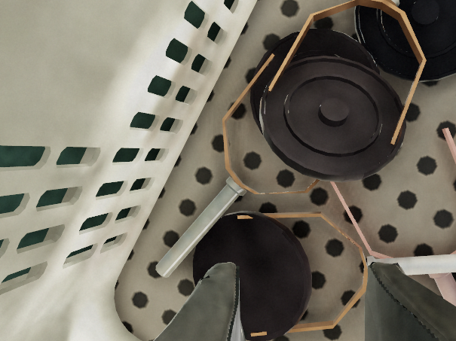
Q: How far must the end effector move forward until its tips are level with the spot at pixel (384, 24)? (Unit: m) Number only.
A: 0.199
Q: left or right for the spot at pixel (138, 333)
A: left
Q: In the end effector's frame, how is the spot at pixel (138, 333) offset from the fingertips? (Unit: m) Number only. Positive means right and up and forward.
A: (-0.069, -0.158, 0.157)
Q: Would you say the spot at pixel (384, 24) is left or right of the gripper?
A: right
